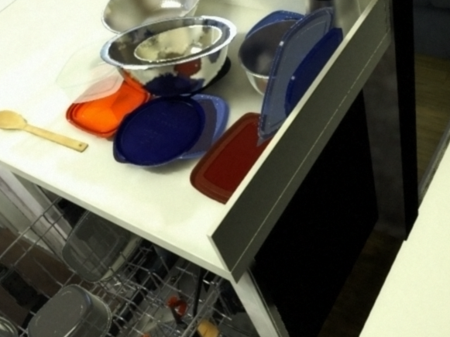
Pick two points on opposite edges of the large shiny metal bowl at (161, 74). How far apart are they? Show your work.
Real size ≈ 22.5 cm
Opposite edges: (116, 68), (227, 45)
Apparent size = √((227 - 116)² + (68 - 45)²) = 113 px
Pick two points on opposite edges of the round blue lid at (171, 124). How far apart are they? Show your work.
Real size ≈ 19.0 cm
Opposite edges: (117, 152), (203, 109)
Apparent size = √((203 - 117)² + (152 - 109)²) = 96 px
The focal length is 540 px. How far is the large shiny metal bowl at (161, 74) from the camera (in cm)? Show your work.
Depth = focal length · real size / apparent size = 540 · 22.5 / 113 = 107.5 cm
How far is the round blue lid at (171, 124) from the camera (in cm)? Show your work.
Depth = focal length · real size / apparent size = 540 · 19.0 / 96 = 106.9 cm
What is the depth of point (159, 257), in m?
1.346
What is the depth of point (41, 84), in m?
1.332
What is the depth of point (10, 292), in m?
1.262
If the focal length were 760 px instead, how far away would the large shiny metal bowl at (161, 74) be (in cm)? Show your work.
Depth = focal length · real size / apparent size = 760 · 22.5 / 113 = 151.3 cm
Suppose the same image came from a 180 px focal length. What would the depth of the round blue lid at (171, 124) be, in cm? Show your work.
Depth = focal length · real size / apparent size = 180 · 19.0 / 96 = 35.6 cm
